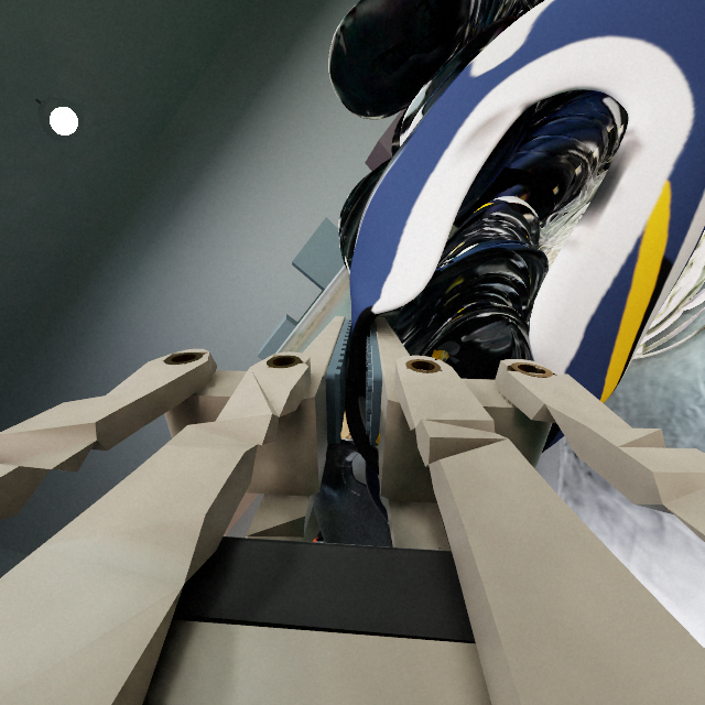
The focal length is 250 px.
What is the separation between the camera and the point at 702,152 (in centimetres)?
6.9

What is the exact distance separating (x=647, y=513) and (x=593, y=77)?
25.6 centimetres

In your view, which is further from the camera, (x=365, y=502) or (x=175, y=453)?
(x=365, y=502)

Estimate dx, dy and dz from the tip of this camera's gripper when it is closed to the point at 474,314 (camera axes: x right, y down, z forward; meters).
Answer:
(0.112, -0.031, 0.127)

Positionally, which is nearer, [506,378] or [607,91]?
[506,378]

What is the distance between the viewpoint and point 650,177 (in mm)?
63

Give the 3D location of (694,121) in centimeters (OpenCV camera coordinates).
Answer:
(9.8, -6.6, 7.0)

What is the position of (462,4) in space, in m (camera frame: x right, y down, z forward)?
(0.168, -0.532, 0.377)

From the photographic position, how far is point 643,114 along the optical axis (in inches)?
2.79

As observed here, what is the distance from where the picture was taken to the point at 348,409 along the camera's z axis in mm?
73

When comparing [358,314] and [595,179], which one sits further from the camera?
[595,179]

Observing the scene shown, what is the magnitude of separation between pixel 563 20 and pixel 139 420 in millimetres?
164

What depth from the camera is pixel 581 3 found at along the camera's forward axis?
8.3cm

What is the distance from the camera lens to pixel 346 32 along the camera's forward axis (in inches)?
14.97

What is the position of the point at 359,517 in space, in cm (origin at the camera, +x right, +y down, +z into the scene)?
(1.0, 23.8, 35.6)

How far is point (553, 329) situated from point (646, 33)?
107 mm

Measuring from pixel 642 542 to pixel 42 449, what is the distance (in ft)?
0.96

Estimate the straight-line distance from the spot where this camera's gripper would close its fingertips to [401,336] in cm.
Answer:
17.6

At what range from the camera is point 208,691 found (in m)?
0.01

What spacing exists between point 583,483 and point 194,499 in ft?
0.96

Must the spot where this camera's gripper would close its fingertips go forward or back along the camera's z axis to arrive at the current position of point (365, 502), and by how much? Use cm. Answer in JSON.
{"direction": "forward", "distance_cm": 26.2}

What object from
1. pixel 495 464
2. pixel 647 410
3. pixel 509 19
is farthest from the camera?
pixel 509 19

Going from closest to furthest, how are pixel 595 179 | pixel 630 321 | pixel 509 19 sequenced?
pixel 630 321, pixel 509 19, pixel 595 179

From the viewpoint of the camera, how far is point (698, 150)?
0.07 metres

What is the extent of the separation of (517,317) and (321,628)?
0.952 feet

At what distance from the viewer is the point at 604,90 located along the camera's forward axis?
0.08 meters

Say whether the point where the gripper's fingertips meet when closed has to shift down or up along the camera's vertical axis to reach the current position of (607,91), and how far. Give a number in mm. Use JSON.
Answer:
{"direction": "up", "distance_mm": 76}
